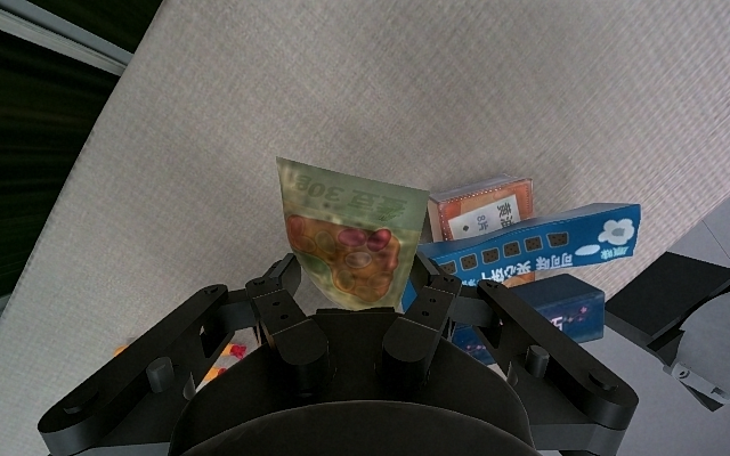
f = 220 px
**Should the hand be moved left or right to match up with the orange snack box at (448,216)?**
right

**How far ahead along the tool axis is the orange snack box at (448,216) from the TCP (centimeters)? A rough figure will do.**
6

